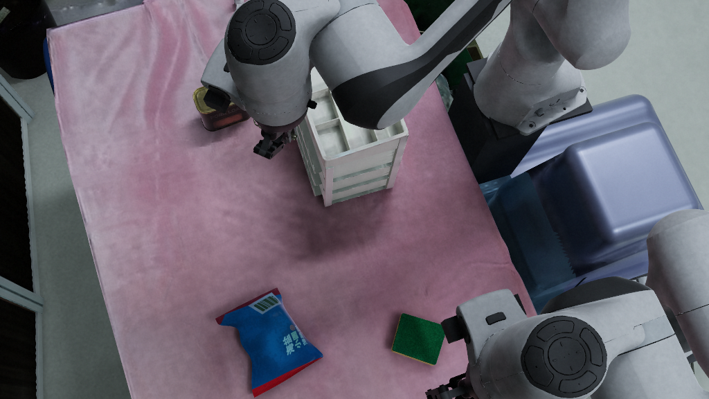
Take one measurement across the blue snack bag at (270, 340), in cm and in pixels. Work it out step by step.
Real size: about 14.7 cm
Edges: (250, 300), (289, 378)
Size in pixels = sqrt((289 - 250)^2 + (378 - 300)^2) = 87 px
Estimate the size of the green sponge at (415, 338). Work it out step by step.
Real size: about 8.2 cm
Edges: (395, 332), (441, 346)
Size in pixels = sqrt((441 - 395)^2 + (346 - 332)^2) = 48 px
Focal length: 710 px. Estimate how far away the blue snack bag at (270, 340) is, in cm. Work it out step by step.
Depth = focal length * real size / size in pixels = 710 * 14.7 / 87 = 120.0 cm
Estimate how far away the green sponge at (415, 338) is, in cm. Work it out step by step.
Depth = focal length * real size / size in pixels = 710 * 8.2 / 48 = 121.3 cm
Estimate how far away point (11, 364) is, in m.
1.703
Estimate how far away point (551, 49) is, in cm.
116.4
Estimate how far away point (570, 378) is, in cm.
59.6
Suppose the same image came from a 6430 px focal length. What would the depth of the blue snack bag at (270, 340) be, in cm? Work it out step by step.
Depth = focal length * real size / size in pixels = 6430 * 14.7 / 87 = 1086.4 cm
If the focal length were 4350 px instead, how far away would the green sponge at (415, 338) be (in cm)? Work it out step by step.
Depth = focal length * real size / size in pixels = 4350 * 8.2 / 48 = 743.1 cm
